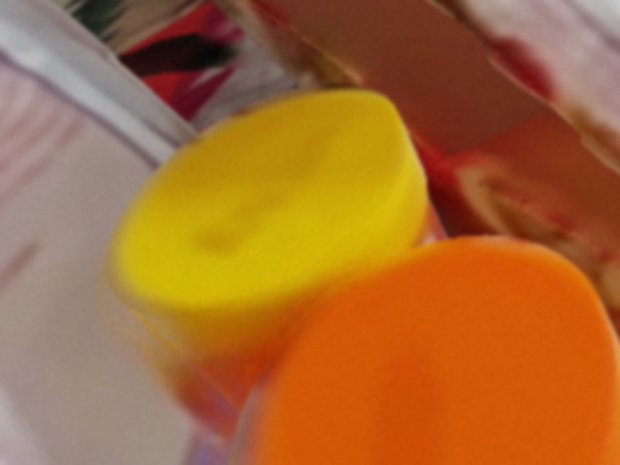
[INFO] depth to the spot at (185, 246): 13.4 cm
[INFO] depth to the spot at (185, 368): 16.8 cm
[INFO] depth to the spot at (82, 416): 14.9 cm
